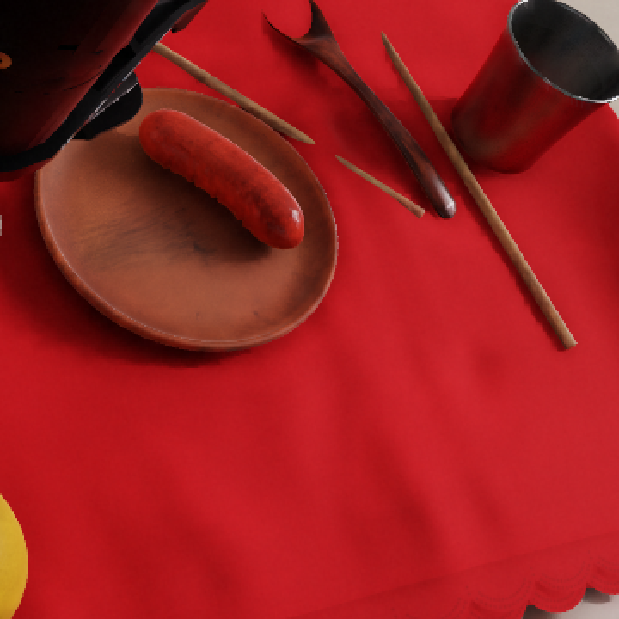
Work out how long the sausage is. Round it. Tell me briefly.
Somewhere around 9 centimeters.

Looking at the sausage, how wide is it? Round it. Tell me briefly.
Around 3 centimeters, I'd say.

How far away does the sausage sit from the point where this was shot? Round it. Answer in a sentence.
That's 43 centimeters.

